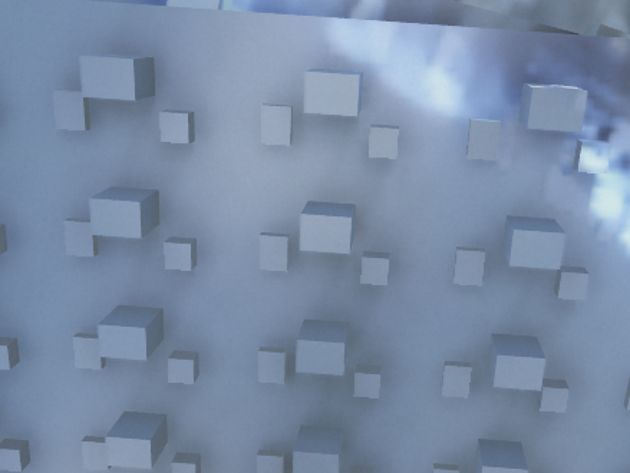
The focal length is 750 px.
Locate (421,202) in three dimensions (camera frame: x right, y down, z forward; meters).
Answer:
(0.020, -0.006, 0.144)

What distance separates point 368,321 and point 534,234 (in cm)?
3.9

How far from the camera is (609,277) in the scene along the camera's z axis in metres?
0.143

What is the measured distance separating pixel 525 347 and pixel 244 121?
0.226 feet

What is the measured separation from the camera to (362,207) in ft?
0.478

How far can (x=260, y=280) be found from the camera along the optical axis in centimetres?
15.2

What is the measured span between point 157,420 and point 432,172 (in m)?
0.078

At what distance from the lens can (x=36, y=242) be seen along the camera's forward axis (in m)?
0.156

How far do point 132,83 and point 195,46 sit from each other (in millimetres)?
15

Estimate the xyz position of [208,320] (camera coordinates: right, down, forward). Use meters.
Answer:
(-0.022, 0.017, 0.156)

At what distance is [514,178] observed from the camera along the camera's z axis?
141 mm

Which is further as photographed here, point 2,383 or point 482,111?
point 2,383

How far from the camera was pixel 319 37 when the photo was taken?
139mm

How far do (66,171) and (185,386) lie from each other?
4.9 cm

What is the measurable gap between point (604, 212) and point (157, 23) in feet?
0.294

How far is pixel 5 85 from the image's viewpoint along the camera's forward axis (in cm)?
14.8

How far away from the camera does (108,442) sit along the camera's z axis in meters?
0.153

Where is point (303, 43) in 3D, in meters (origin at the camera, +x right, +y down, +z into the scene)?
(-0.002, -0.034, 0.139)

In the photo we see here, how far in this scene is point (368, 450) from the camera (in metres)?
0.159

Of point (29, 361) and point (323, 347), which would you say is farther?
point (29, 361)
